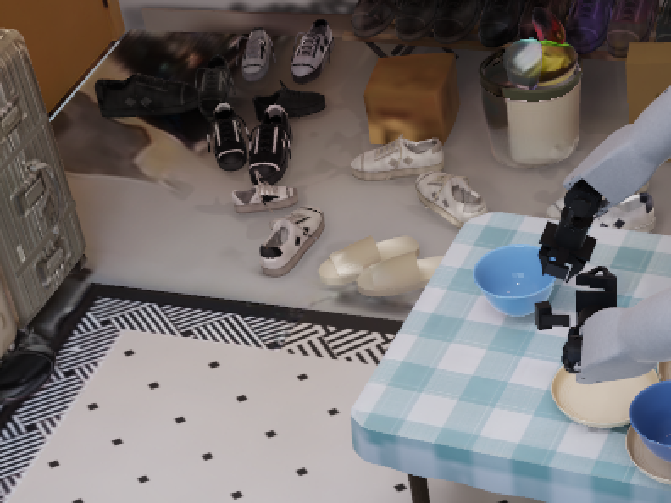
distance from camera to the bin at <539, 114> (feet) = 14.2
which farther the spot at <658, 124> vs the brown carton at <405, 105> = brown carton at <405, 105>
distance camera to the spot at <149, 97> (feet) = 16.2
farther object (the spot at <548, 280> | the spot at <531, 39>) = spot at <531, 39>
